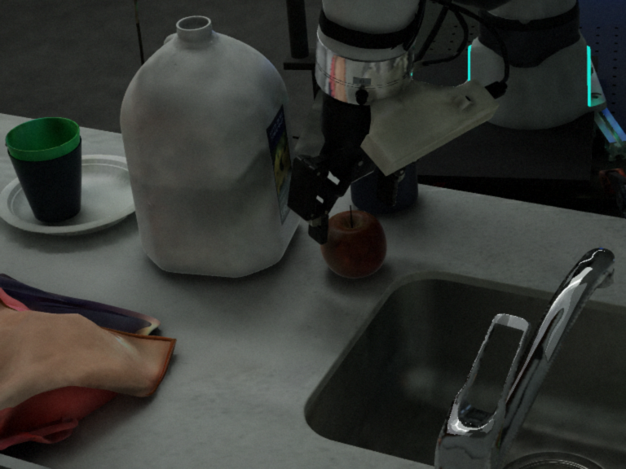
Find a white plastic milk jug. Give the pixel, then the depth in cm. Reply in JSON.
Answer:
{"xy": [227, 221], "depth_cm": 135.9}

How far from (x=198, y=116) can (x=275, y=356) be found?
0.233 meters

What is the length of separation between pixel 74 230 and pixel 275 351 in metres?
0.297

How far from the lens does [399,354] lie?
1.448 m

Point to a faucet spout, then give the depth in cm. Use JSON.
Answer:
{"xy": [543, 344], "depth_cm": 108.9}

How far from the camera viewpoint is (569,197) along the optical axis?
1.650m

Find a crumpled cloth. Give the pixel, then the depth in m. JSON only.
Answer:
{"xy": [108, 352], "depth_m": 1.252}

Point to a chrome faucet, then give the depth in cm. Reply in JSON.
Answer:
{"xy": [469, 436], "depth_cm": 102.7}

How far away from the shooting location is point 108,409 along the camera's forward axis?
4.097 feet

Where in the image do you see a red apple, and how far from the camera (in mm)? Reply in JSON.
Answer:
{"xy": [365, 255], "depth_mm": 1363}

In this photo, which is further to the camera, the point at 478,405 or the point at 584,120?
the point at 584,120

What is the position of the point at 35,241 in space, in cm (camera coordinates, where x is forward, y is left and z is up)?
(149.9, 29.6, -0.7)

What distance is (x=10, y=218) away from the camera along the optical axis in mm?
1505

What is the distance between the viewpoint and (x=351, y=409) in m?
1.363

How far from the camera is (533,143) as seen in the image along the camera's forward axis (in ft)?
5.485

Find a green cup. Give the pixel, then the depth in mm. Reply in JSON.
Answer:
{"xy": [56, 141], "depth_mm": 1536}

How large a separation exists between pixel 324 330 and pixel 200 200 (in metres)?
0.173

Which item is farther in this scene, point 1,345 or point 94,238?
point 94,238

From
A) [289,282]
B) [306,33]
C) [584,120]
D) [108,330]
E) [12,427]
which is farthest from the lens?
[306,33]

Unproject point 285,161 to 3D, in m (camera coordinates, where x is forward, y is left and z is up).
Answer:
(1.397, 0.027, 0.072)

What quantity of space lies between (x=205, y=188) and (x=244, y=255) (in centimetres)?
8.3

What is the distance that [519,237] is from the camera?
4.690ft

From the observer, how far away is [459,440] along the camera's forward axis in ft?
3.371
